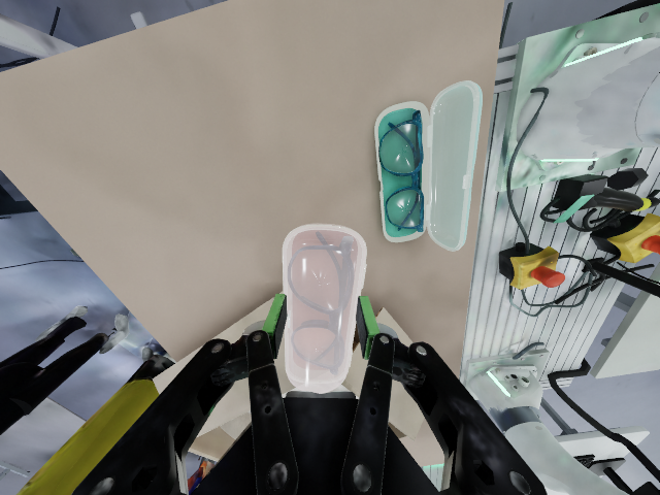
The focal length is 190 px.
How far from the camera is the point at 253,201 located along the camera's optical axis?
0.864 feet

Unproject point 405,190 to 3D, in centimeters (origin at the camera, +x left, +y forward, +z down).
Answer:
(-9.5, 24.1, -7.2)

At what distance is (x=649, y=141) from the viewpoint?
23.5cm

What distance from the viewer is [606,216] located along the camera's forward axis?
431 millimetres

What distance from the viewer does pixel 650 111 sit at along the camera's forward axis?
8.55 inches

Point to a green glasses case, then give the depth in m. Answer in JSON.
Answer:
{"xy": [454, 103], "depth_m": 0.193}

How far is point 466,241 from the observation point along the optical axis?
30.0 cm

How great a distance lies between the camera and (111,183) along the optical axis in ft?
0.812

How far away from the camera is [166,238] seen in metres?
0.283

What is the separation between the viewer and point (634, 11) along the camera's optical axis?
0.947ft

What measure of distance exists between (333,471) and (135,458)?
0.063m

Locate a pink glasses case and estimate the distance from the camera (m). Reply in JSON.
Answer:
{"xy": [320, 308], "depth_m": 0.139}

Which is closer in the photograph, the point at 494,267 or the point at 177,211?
the point at 177,211

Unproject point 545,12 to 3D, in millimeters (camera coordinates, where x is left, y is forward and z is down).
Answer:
(-929, 833, -1014)

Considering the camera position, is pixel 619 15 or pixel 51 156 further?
pixel 619 15

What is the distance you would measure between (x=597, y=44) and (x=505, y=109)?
125 mm

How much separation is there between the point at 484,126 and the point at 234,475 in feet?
1.156

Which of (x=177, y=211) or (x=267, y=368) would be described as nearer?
(x=267, y=368)

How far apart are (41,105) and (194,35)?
191 millimetres
